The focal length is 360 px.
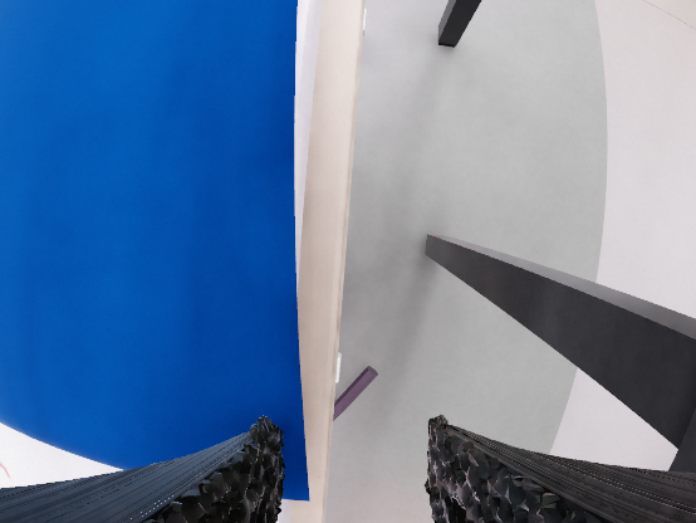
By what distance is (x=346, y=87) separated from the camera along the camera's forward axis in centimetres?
9.0

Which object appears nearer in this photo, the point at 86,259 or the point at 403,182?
the point at 86,259

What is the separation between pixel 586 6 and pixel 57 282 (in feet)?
3.672

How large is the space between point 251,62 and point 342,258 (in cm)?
5.4

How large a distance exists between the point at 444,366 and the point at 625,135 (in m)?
0.731

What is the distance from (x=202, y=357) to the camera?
7.7 cm

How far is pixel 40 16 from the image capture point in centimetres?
6.5

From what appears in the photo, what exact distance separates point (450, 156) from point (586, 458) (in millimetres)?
941

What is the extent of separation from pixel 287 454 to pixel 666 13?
1.376 meters

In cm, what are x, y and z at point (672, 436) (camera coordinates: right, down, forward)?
(12.8, 6.9, 9.1)

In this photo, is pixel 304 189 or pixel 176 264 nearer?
pixel 176 264

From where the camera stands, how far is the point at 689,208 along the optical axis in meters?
0.695

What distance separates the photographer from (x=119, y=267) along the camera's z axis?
75 mm

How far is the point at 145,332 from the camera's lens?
7.7 cm

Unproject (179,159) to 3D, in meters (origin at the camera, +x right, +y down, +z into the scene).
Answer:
(-0.036, -0.022, 0.071)

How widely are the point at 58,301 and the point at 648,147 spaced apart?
3.586ft

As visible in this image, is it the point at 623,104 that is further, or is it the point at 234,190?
the point at 623,104

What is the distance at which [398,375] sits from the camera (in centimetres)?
78.8

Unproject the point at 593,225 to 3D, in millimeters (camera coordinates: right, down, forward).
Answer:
(578, -84, 720)

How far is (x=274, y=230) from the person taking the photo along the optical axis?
7.3cm

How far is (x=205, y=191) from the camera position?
0.234 ft
